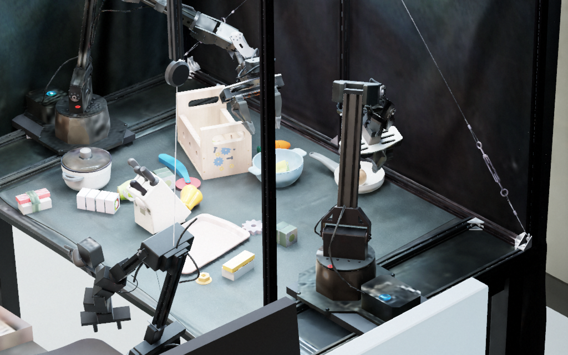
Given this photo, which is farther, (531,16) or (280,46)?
(280,46)

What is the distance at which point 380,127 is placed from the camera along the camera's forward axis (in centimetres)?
435.5

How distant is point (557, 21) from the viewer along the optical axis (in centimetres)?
397.6

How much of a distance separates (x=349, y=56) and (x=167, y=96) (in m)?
0.610

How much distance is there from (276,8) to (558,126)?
3.080 ft

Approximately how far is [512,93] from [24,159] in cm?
123.0

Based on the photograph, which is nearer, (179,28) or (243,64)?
(179,28)

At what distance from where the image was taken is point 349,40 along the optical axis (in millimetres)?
4502

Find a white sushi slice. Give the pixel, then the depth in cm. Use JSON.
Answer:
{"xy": [89, 197], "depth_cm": 442.2}

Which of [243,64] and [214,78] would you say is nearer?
[243,64]

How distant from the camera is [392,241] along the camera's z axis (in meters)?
4.307

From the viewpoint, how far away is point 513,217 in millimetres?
4286

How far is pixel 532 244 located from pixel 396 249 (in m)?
0.299

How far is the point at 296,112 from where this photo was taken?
4.765 metres

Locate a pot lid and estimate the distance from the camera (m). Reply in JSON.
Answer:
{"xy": [83, 162], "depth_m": 4.495}

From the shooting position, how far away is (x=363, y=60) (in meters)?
4.499

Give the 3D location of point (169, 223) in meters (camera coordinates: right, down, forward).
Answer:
(-0.257, 0.104, 4.352)

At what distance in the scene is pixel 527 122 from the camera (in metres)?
4.147

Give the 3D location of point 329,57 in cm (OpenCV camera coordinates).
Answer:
(10.8, -28.3, 459.0)
